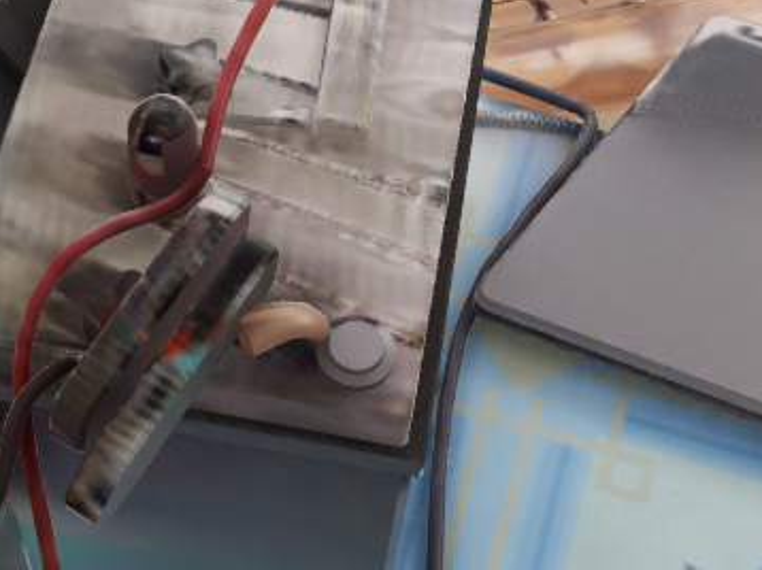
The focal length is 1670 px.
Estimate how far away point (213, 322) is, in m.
0.439
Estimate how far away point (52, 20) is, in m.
0.532
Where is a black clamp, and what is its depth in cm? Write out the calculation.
Location: (173, 294)
Edges: (57, 439), (278, 253)
Apparent size = √((278 − 57)² + (439 − 253)²) = 289 px
Real size ≈ 7.6 cm
Depth = focal length × real size ÷ apparent size = 1670 × 7.6 ÷ 289 = 43.9 cm
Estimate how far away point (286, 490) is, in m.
0.505
